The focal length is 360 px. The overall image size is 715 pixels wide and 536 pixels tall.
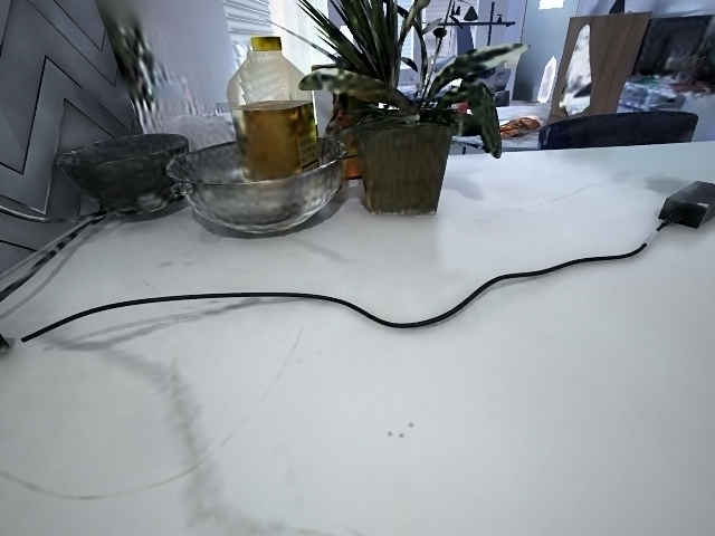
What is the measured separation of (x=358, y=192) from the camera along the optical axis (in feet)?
2.305

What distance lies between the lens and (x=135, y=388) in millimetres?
321

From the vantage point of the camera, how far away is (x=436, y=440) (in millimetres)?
262

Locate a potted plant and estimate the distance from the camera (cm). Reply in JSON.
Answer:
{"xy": [389, 160], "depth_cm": 54.3}

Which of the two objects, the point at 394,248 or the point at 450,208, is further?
the point at 450,208

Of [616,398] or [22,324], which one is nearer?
[616,398]

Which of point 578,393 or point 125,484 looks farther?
point 578,393

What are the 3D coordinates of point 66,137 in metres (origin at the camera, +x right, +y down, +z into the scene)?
(-0.502, -0.225, 0.624)

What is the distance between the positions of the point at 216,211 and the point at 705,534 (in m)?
0.541

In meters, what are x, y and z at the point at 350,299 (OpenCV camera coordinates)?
(-0.008, 0.036, 0.412)

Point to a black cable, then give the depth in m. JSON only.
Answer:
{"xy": [126, 304], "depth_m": 0.350}

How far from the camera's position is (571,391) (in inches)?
11.44

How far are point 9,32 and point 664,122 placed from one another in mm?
1445

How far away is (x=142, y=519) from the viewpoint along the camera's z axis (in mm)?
229

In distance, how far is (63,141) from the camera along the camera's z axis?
617 mm

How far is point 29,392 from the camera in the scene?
324 mm

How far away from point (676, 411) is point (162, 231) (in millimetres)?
674

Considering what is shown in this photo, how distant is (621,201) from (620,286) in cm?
27.1

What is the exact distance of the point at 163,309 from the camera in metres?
0.417

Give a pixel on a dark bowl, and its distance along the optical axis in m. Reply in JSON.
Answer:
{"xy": [117, 179], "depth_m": 0.551}
